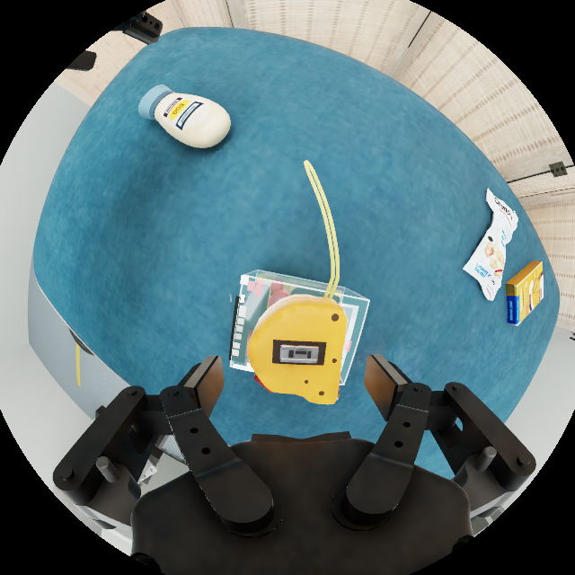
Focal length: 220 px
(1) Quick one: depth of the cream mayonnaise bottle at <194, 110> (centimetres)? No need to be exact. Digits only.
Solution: 18
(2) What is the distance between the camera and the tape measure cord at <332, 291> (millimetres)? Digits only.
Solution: 159
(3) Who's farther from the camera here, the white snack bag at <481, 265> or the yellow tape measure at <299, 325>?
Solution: white snack bag
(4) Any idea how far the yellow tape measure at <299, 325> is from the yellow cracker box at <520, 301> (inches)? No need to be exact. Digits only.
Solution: 17
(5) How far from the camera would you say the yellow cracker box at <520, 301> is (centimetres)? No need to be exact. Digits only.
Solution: 23
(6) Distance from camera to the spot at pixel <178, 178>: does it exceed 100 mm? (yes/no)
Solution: Yes.
